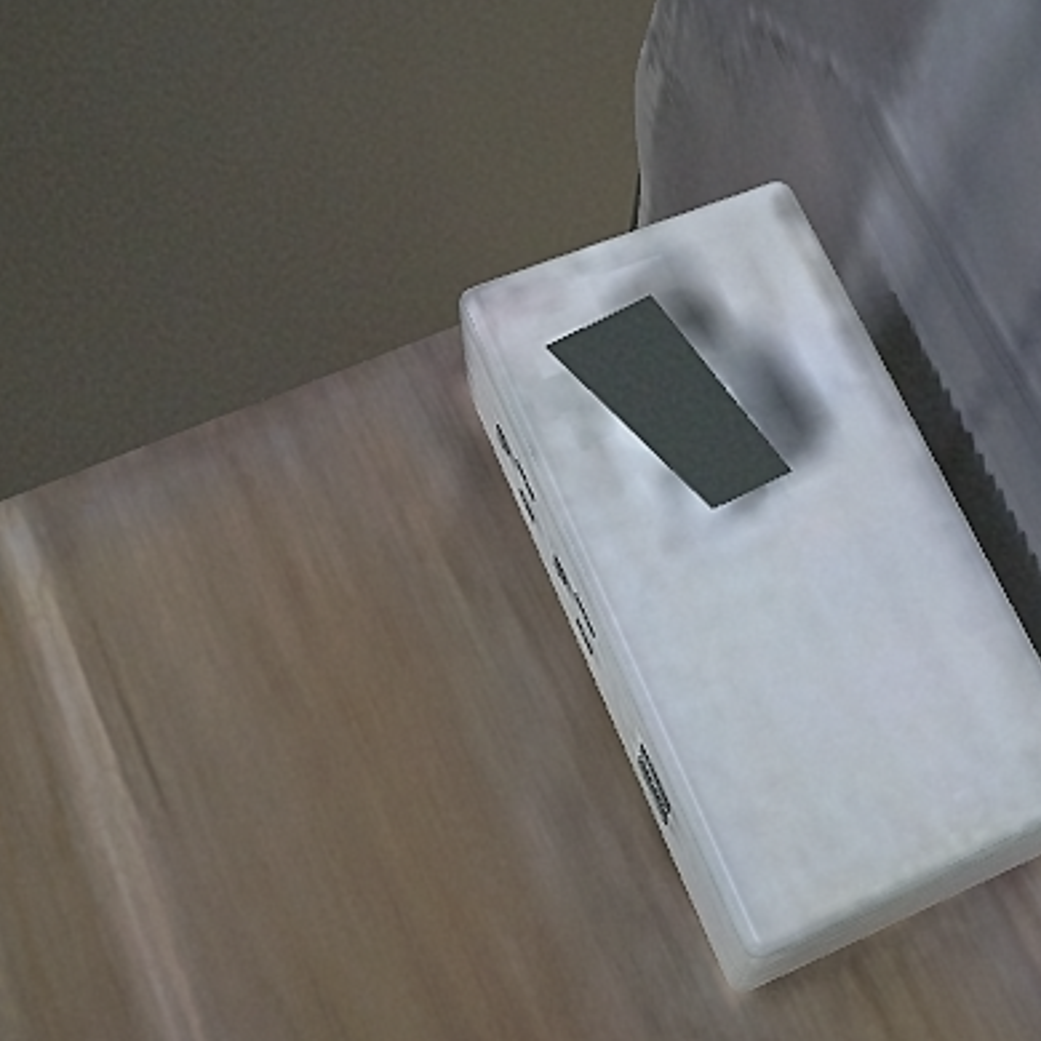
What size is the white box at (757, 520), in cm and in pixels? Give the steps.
Actual size ≈ 14.0 cm
Edge pixels: (631, 232), (926, 907)
Apparent size = √((926 - 631)² + (907 - 232)²) = 737 px
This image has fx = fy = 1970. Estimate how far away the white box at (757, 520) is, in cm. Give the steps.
Depth = focal length × actual size / apparent size = 1970 × 14.0 / 737 = 37.4 cm
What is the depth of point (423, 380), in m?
0.423
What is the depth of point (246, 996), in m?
0.368
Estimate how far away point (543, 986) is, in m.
0.373
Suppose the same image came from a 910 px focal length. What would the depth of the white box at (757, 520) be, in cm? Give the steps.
Depth = focal length × actual size / apparent size = 910 × 14.0 / 737 = 17.3 cm
